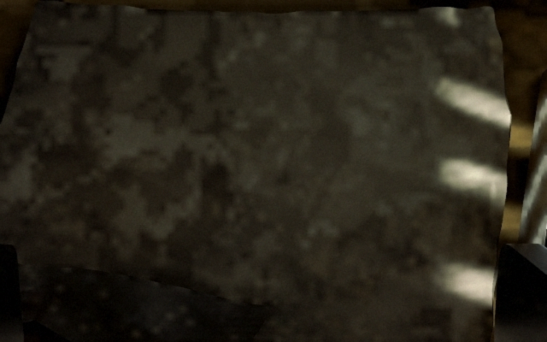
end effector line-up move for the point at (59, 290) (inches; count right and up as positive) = -2.4, -1.0
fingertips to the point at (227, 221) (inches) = 2.6
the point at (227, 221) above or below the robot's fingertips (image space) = above
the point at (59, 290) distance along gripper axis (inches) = 2.3
